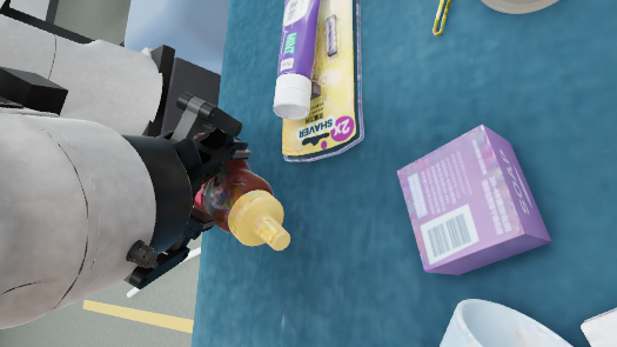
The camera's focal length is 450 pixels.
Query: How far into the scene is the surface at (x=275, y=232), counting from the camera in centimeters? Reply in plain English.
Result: Somewhere near 31.7 centimetres.
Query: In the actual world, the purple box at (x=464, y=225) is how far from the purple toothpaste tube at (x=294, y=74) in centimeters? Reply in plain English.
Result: Around 21.3 centimetres, point to point.
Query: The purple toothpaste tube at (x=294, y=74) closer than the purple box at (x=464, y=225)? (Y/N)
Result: N
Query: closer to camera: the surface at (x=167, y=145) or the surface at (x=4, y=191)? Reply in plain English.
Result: It's the surface at (x=4, y=191).
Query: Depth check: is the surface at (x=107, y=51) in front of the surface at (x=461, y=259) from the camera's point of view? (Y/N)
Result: N
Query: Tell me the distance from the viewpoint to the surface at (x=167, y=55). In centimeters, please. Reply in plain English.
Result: The surface at (x=167, y=55) sits about 70.4 centimetres away.
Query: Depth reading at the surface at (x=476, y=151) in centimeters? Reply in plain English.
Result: Maybe 26.5 centimetres.
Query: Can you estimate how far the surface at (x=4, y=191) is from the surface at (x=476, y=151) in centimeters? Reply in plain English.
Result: I get 22.9 centimetres.
